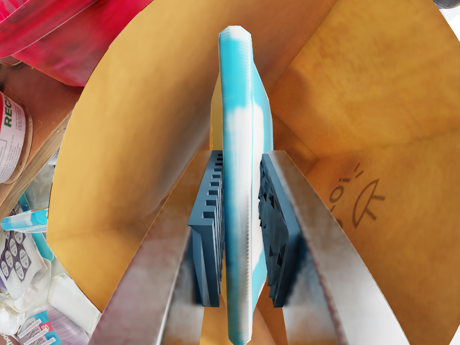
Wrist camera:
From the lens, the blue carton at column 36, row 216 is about 17.1 cm away.
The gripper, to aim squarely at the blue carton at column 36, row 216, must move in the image down.
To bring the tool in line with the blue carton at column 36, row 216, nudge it left.
